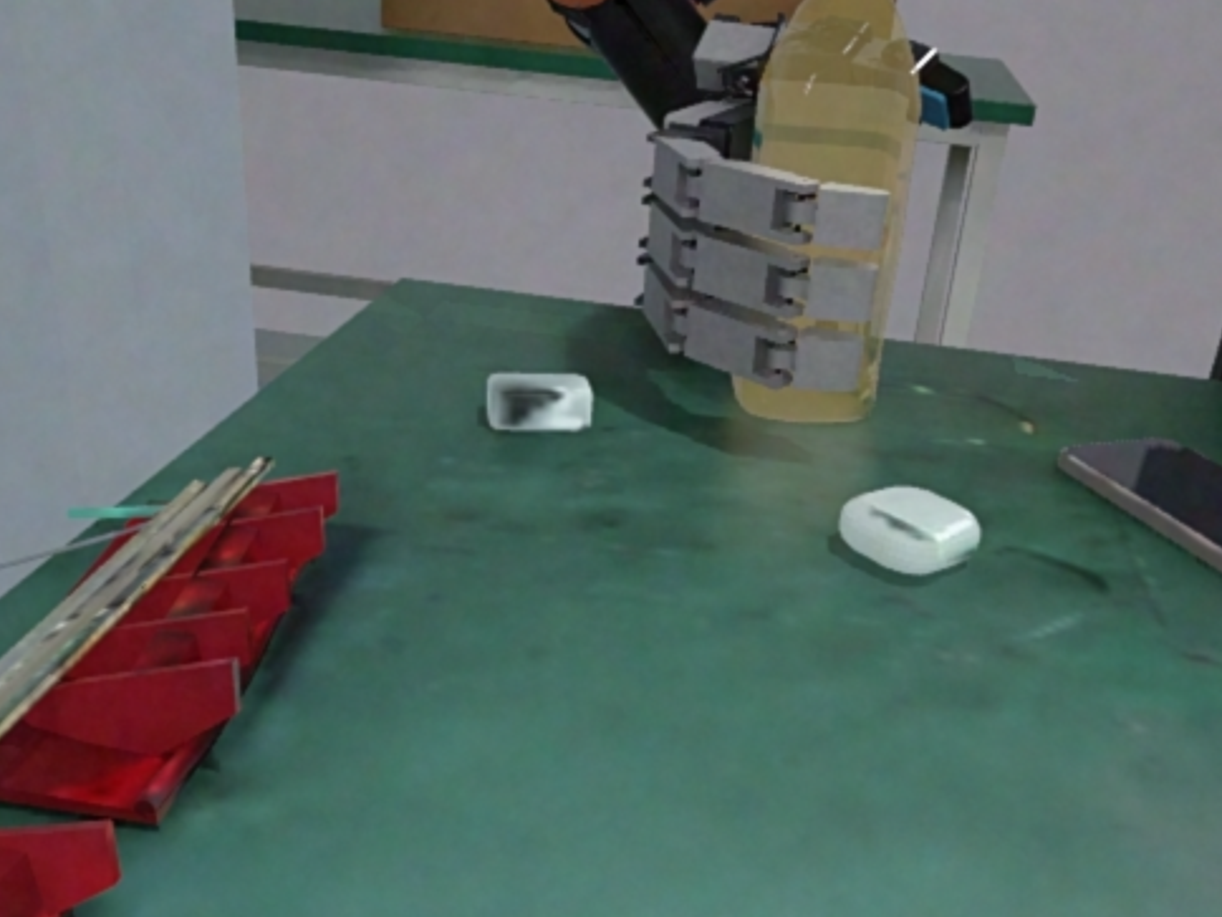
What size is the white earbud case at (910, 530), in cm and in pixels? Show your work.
Actual size ~ 5.7 cm
Opposite edges: (840, 530), (979, 530)
Size in the image = 979 - 840 = 139 px
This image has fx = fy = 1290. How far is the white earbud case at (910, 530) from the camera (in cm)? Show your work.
Depth = focal length * actual size / size in the image = 1290 * 5.7 / 139 = 52.9 cm
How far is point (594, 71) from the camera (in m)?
1.935
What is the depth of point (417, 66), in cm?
199.5
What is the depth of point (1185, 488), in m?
0.613
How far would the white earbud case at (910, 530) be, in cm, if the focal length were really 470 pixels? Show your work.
Depth = focal length * actual size / size in the image = 470 * 5.7 / 139 = 19.3 cm
